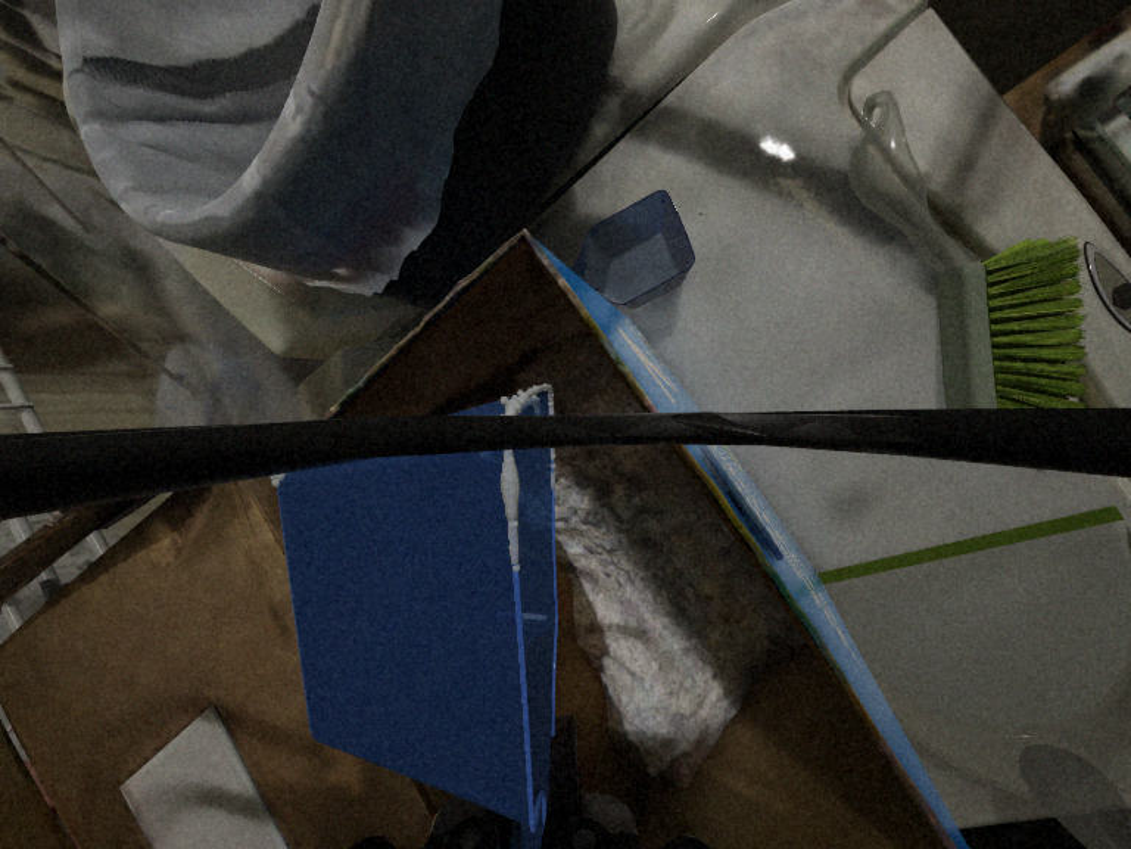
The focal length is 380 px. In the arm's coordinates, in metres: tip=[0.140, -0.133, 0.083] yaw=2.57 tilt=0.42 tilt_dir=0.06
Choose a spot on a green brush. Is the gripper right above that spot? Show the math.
Green brush: at (977, 311)
Spot straight below the gripper: (634, 534)
Error right in the picture ≈ 0.215 m
Error up in the picture ≈ 0.157 m
Picture right, in the arm's axes = (cos(yaw), sin(yaw)) = (cos(2.57), sin(2.57)) = (-0.841, 0.541)
Picture up, in the arm's axes = (-sin(yaw), cos(yaw)) = (-0.541, -0.841)
Move = error right × picture right + error up × picture up = 0.215 × (-0.841, 0.541) + 0.157 × (-0.541, -0.841) = (-0.266, -0.016) m
Target = tip + move = (0.140, -0.133) + (-0.266, -0.016) = (-0.126, -0.149) m
Length of the move = √((-0.266)² + (-0.016)²) = 0.266 m
Lined up (within 0.02 m)? 0.266 ≥ 0.02, so no
